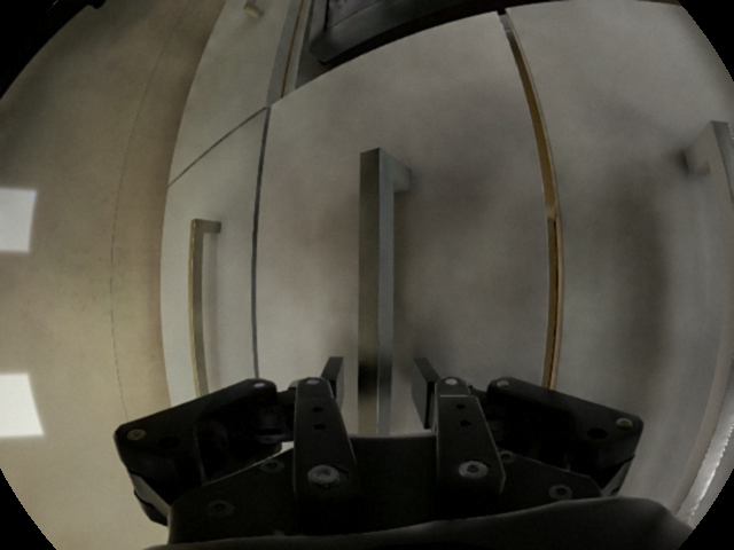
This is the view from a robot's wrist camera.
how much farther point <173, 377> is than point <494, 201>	27.4 cm.
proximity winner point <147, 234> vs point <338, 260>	Point <338, 260>.
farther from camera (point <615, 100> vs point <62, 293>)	Point <62, 293>.
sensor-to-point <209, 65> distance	38.5 cm.
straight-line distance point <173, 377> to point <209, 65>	58.1 cm.
